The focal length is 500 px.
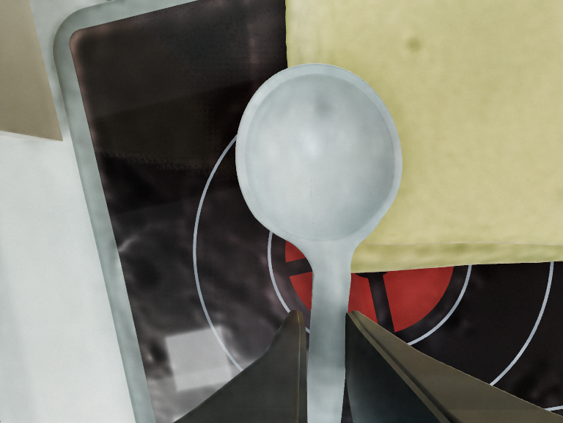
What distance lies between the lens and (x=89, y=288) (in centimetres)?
16.1

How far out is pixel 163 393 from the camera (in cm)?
15.6

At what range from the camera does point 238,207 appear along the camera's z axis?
15.2 cm

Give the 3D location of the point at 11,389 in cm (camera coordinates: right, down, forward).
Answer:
(-9.0, 5.9, 16.5)

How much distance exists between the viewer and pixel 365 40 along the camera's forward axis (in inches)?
5.50

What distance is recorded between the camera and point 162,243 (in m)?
0.15

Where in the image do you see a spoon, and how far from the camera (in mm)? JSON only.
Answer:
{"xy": [333, 144], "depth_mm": 118}

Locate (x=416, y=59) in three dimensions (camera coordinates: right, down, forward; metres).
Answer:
(0.038, -0.043, 0.139)

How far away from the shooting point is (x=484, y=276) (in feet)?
0.48

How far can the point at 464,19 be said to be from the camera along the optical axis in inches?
5.40

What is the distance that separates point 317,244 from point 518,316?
0.246ft

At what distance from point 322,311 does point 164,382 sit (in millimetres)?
70

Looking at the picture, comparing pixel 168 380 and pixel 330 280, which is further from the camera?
pixel 168 380

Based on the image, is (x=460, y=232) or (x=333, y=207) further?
(x=460, y=232)

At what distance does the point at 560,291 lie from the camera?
146 millimetres

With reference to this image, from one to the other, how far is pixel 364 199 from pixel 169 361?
8.4cm

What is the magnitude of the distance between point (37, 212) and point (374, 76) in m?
0.11

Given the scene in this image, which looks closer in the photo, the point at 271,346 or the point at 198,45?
the point at 271,346
